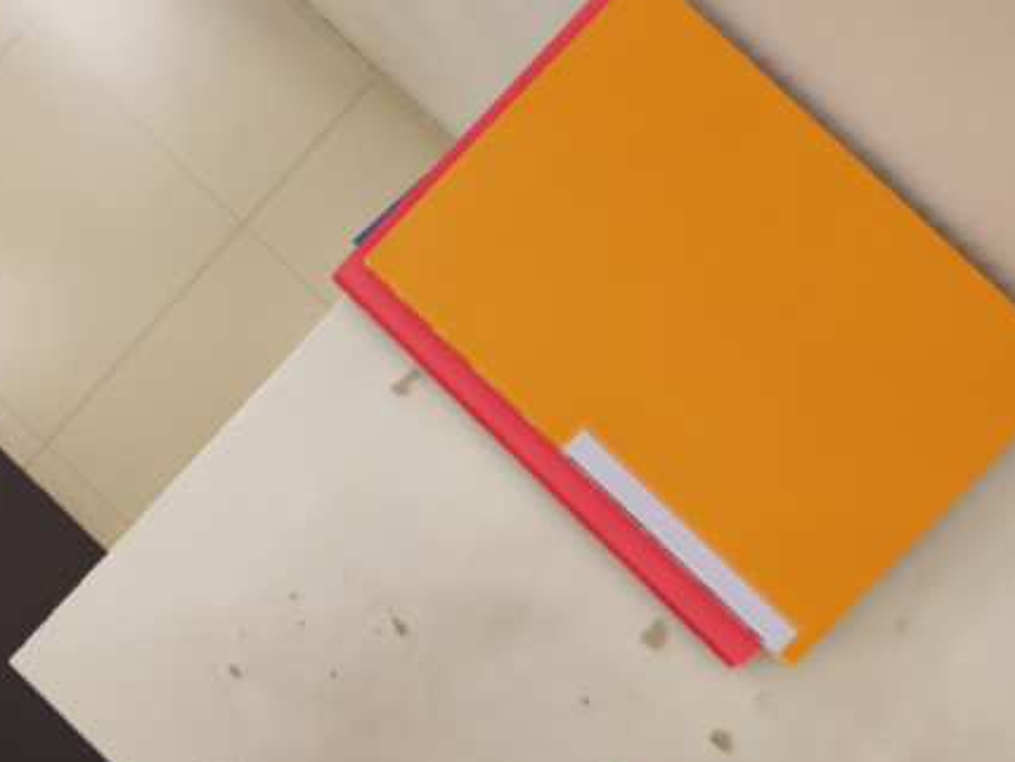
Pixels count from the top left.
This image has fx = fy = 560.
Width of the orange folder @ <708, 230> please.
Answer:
roughly 9.5 inches
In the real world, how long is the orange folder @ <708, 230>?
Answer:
roughly 13.8 inches
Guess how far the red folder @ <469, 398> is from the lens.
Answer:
roughly 13.9 inches
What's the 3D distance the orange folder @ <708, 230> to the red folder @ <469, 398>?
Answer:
roughly 6.8 inches
